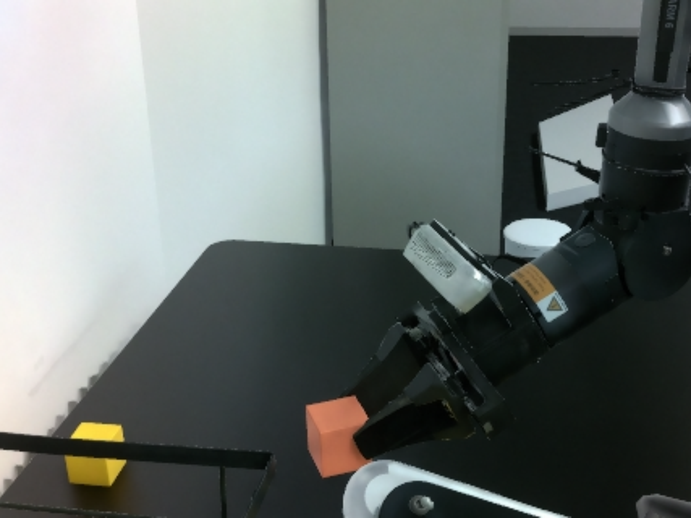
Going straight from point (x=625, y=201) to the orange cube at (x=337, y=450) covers 9.6 inches.
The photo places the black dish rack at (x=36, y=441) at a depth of 24.6 inches.
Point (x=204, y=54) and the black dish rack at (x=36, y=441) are 40.3 inches apart.
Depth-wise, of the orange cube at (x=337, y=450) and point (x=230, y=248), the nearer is the orange cube at (x=337, y=450).
